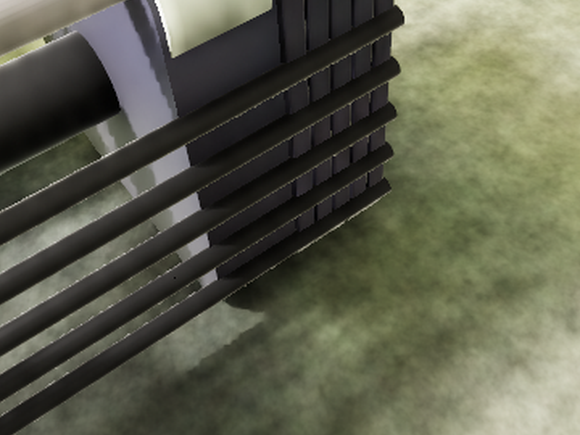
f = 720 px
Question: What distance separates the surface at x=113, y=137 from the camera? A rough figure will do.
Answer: 30 centimeters

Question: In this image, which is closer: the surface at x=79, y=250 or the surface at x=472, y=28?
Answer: the surface at x=79, y=250

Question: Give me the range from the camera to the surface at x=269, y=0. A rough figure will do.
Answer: 19 centimeters

